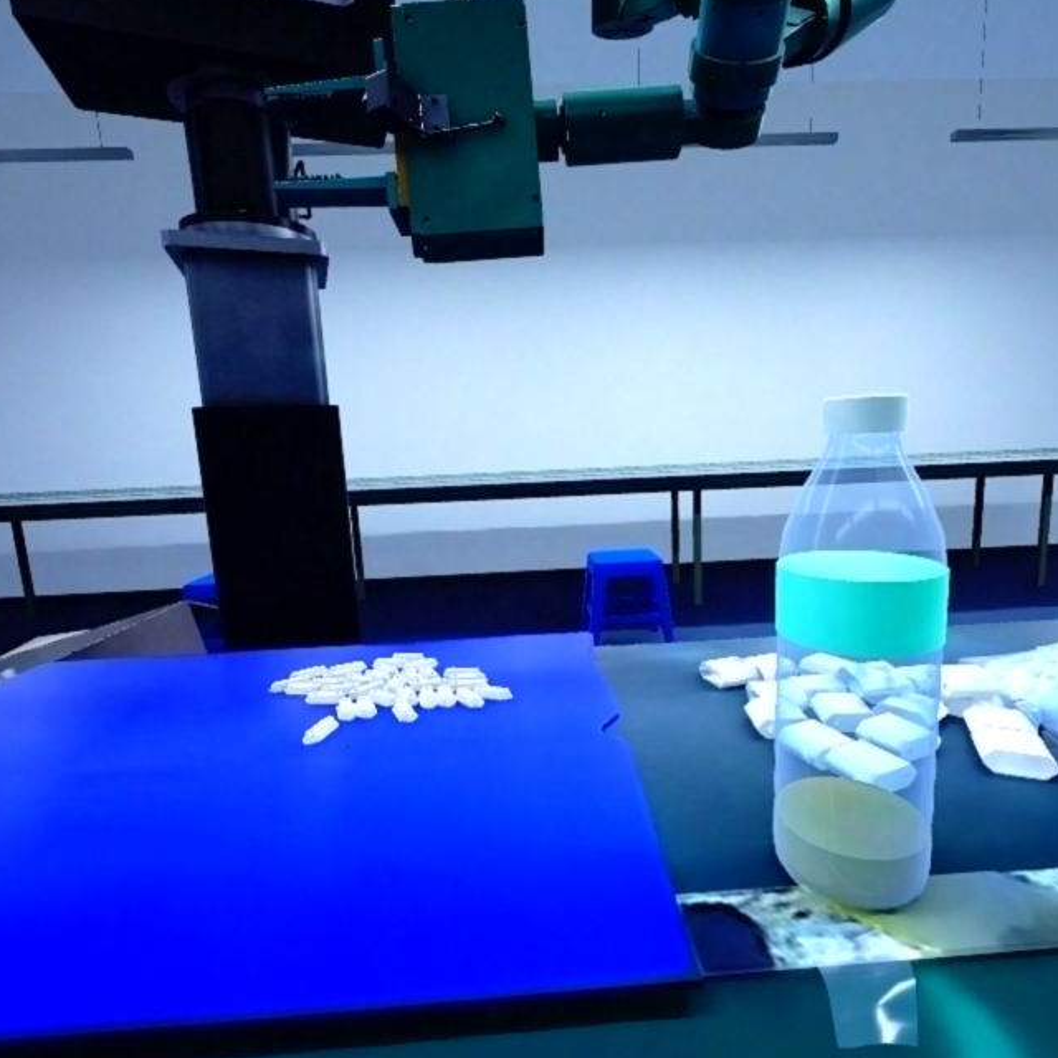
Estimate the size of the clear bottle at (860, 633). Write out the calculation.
Physical size ≈ 18.2 cm
Endpoints: (858, 907), (863, 433)
Size in the image = √((863 - 858)² + (907 - 433)²) = 474 px
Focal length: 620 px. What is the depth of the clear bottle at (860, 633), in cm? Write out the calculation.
Distance = focal length · physical size / size in the image = 620 · 18.2 / 474 = 23.8 cm
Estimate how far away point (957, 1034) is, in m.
0.20
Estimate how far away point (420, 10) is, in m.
0.40
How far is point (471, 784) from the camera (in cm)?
34.7
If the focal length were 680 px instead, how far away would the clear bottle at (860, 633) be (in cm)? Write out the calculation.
Distance = focal length · physical size / size in the image = 680 · 18.2 / 474 = 26.1 cm
